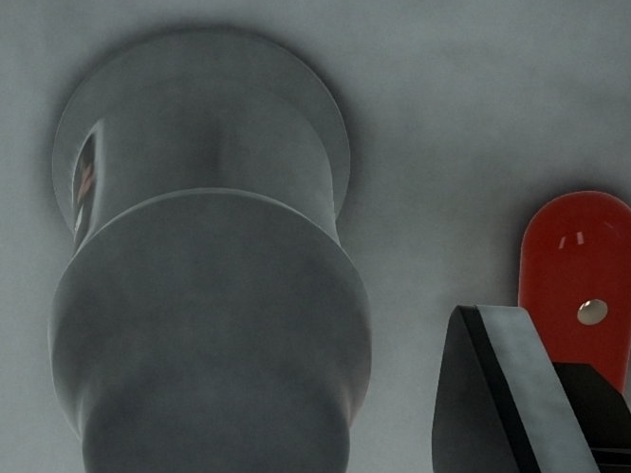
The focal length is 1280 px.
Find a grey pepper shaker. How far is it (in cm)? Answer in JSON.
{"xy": [176, 413], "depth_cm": 12.7}
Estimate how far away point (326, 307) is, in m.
0.14
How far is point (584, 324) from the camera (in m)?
0.19
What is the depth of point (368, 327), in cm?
14.6
